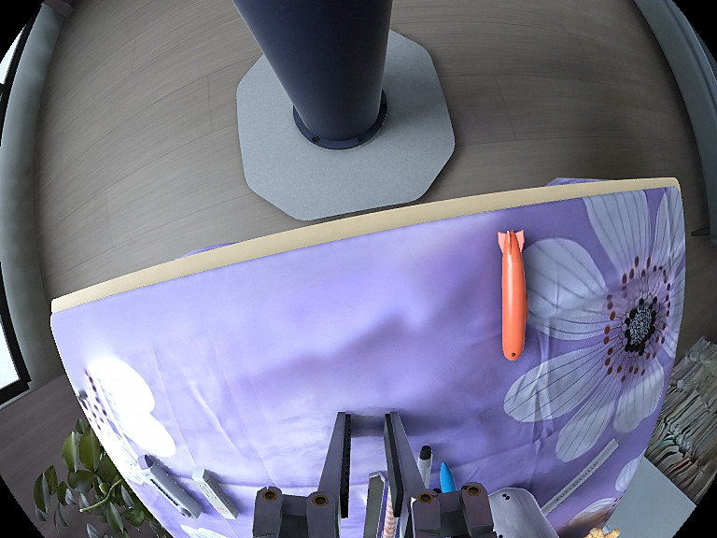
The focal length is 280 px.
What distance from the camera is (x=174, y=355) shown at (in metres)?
0.152

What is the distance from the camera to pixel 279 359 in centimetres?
14.9

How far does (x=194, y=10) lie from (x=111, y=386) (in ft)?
3.558

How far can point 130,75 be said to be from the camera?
0.580 meters

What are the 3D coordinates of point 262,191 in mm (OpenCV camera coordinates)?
(-216, -173, 601)

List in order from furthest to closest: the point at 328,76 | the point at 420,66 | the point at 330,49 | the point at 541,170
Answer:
the point at 541,170, the point at 420,66, the point at 328,76, the point at 330,49

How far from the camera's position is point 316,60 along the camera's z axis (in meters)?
0.260

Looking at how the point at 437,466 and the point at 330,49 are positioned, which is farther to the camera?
the point at 330,49

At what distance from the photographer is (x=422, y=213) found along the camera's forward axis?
14.2 cm

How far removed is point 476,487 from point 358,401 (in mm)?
85

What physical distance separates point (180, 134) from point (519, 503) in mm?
940

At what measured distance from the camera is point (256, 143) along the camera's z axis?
0.587 metres

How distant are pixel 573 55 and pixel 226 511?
126.7 cm

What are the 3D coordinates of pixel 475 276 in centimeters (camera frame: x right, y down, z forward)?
(6.2, 0.4, 14.1)

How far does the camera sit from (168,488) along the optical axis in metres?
0.158

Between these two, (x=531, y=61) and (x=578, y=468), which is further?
(x=531, y=61)

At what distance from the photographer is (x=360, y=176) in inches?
23.36
